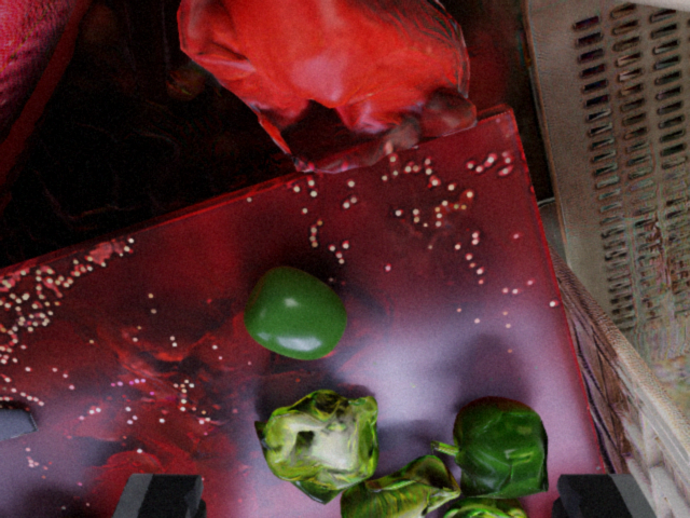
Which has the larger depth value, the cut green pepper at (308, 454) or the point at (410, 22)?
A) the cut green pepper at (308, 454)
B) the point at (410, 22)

A

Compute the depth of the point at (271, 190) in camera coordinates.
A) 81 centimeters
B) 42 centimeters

B

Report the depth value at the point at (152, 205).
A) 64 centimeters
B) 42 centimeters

A

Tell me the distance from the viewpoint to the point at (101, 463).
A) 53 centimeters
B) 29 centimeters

A

